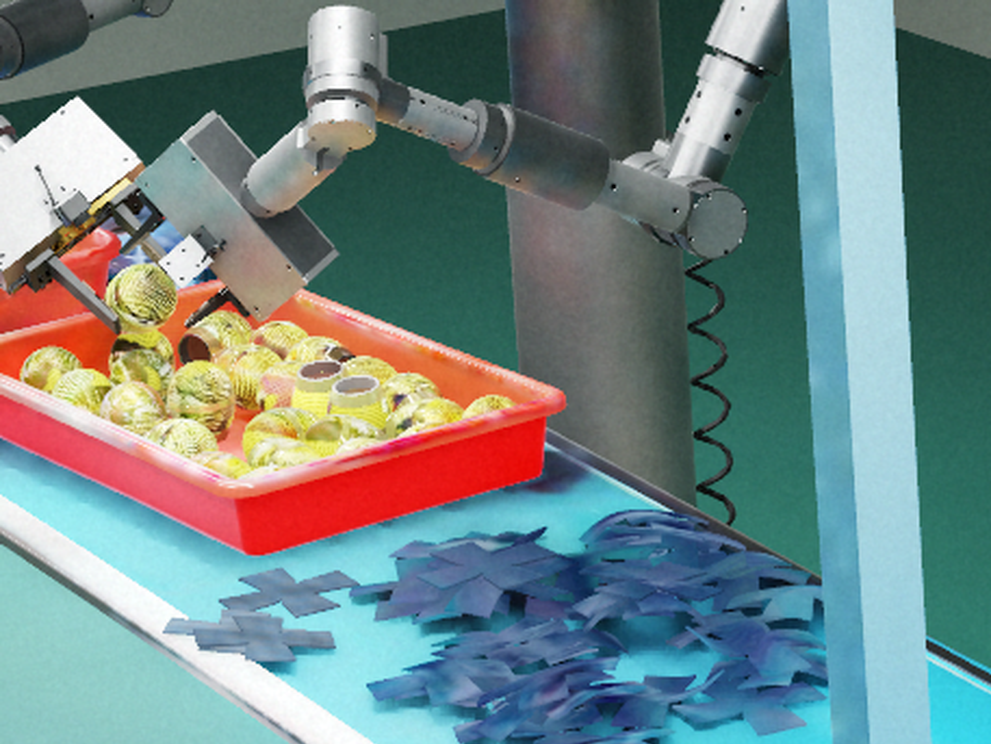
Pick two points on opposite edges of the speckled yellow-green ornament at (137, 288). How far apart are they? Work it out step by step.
True size ≈ 5.5 cm
Edges: (126, 267), (158, 327)
Size in the image = √((158 − 126)² + (327 − 267)²) = 68 px
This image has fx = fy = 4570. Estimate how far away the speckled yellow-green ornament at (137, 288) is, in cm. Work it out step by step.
Distance = focal length × true size / size in the image = 4570 × 5.5 / 68 = 369.6 cm
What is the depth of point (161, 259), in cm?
369.0
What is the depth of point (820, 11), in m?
2.292
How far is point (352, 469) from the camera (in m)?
3.491
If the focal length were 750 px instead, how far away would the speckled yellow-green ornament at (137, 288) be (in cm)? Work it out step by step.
Distance = focal length × true size / size in the image = 750 × 5.5 / 68 = 60.7 cm
